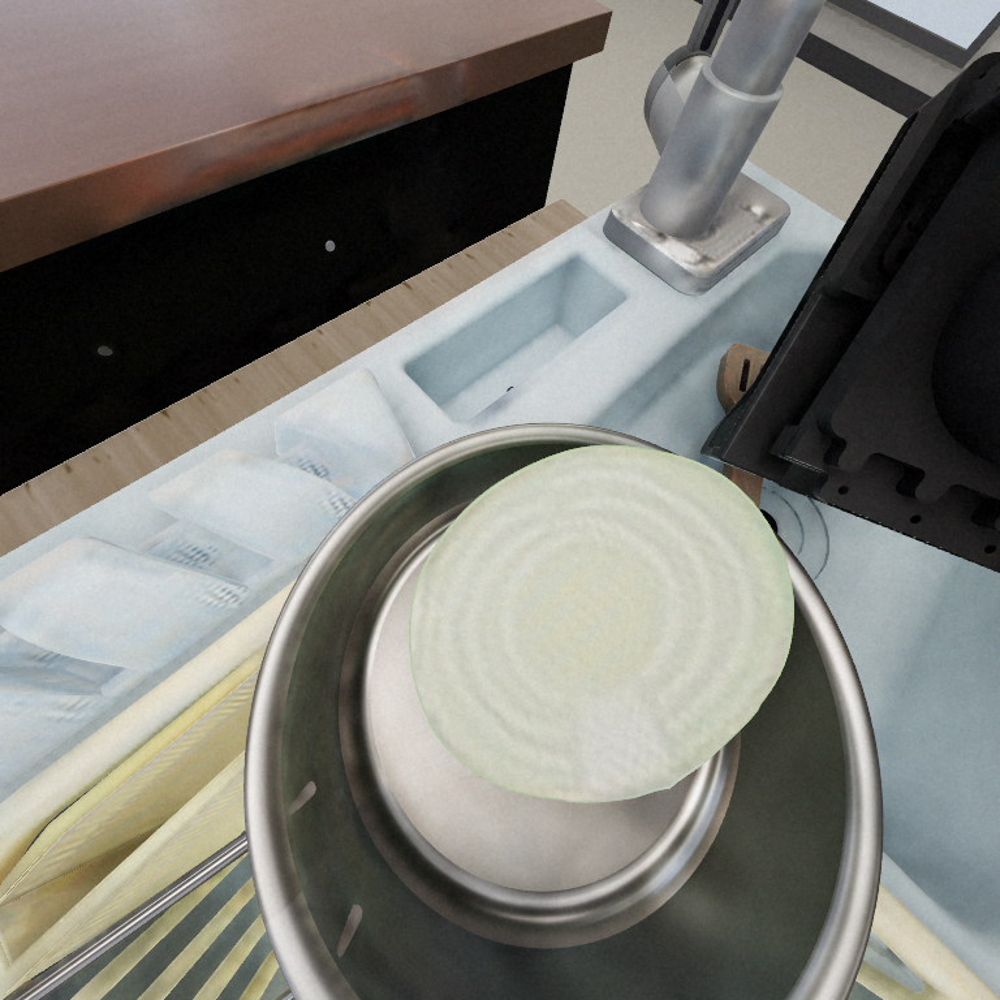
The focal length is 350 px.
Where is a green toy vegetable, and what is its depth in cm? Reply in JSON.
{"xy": [554, 654], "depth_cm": 5.6}
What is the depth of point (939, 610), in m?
0.16
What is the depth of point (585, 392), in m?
0.12
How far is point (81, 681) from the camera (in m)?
0.08
